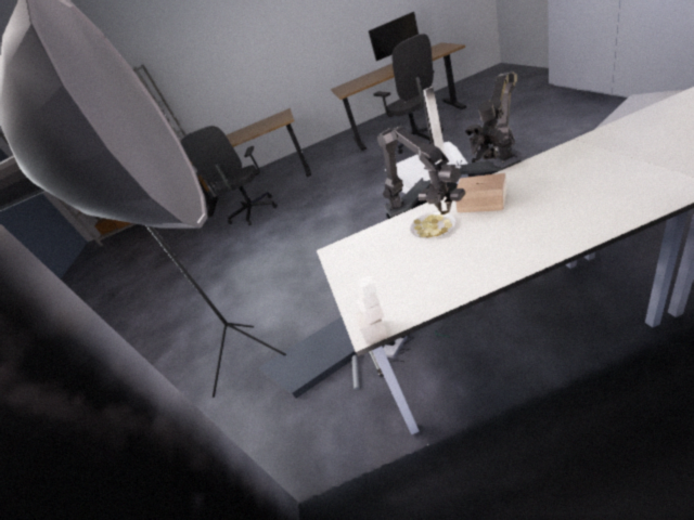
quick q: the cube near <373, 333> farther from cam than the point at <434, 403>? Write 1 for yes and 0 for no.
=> 0
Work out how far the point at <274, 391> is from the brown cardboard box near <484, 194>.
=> Straight line: 5.2 feet.
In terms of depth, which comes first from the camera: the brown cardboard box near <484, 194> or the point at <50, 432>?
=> Should be the point at <50, 432>.
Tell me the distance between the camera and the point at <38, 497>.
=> The depth is 2.0 feet.
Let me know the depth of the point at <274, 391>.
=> Around 7.1 feet.
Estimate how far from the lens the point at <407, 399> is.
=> Maybe 6.0 feet.
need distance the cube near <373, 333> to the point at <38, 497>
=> Approximately 2.8 feet.
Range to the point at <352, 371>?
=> Its depth is about 6.7 feet.
